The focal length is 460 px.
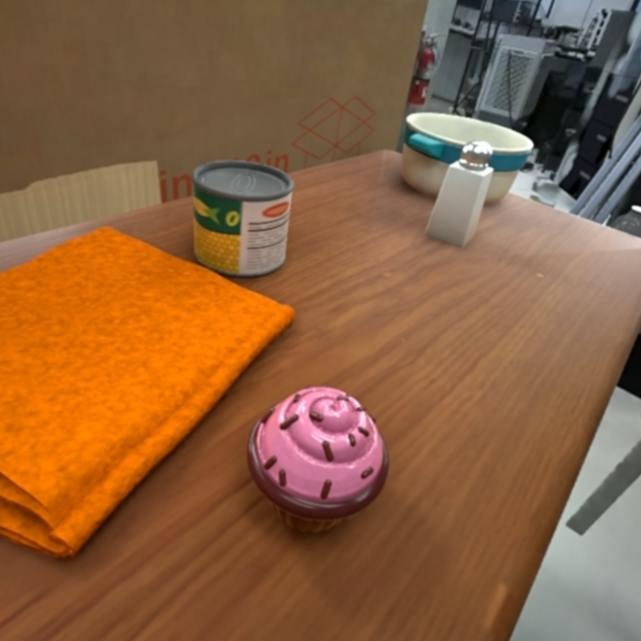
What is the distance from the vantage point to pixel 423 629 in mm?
150

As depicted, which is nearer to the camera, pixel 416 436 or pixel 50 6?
pixel 416 436

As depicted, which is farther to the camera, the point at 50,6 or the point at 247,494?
the point at 50,6

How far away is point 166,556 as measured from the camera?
6.20 inches

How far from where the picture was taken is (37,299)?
0.242 metres

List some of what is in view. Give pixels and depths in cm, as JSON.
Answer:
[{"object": "white salt shaker", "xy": [460, 176], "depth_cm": 37.1}, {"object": "orange folded cloth", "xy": [73, 315], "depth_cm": 23.4}, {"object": "tin can", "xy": [230, 258], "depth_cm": 29.7}]

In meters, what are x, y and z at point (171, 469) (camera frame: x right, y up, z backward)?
(-0.059, -0.059, -0.184)

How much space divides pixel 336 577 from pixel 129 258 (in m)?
0.217

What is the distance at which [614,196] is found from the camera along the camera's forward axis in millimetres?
1194

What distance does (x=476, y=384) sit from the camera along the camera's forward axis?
9.98 inches

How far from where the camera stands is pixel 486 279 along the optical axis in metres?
0.355

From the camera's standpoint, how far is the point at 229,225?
11.16 inches

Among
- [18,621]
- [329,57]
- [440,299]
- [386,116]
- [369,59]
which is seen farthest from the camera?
[386,116]

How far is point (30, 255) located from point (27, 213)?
0.141ft

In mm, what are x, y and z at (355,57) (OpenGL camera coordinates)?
(37, 278, -492)

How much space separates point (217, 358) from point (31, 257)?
0.160 meters

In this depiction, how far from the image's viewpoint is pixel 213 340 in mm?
232

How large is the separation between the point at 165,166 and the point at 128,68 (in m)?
0.077
